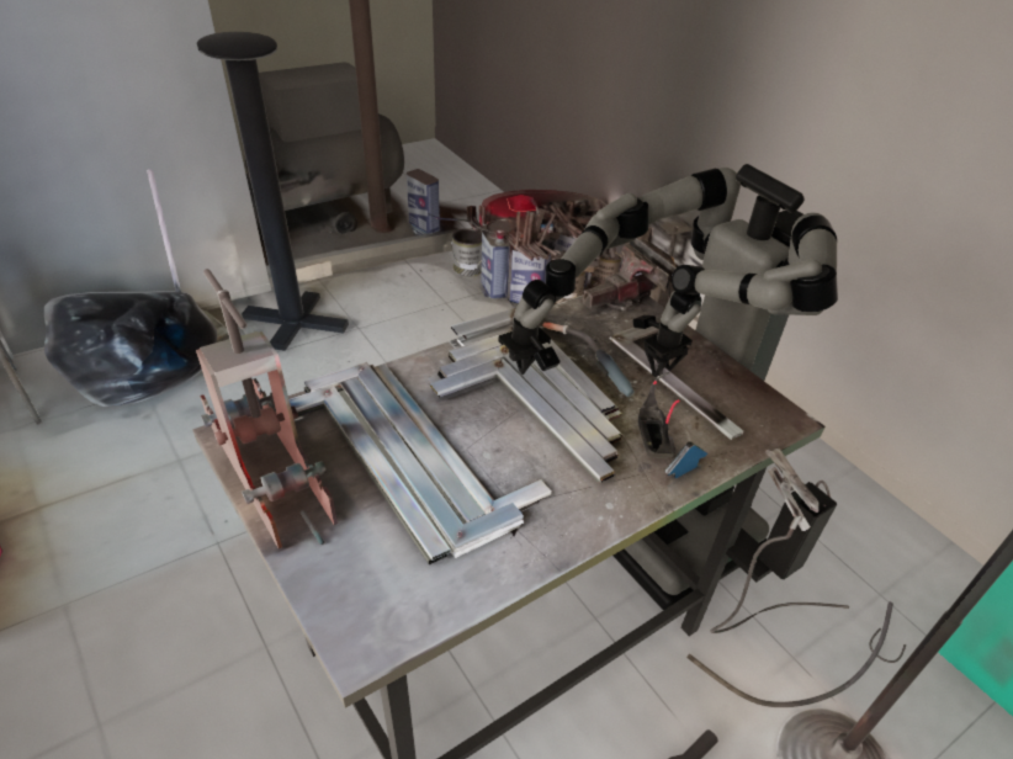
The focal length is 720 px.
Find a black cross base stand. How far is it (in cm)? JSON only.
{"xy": [291, 300], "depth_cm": 320.6}
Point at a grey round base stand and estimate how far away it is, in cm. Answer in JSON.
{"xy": [810, 743], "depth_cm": 207.2}
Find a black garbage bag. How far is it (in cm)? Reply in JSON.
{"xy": [118, 339], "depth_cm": 274.5}
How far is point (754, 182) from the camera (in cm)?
165.6
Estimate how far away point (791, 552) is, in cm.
189.2
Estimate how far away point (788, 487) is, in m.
1.628
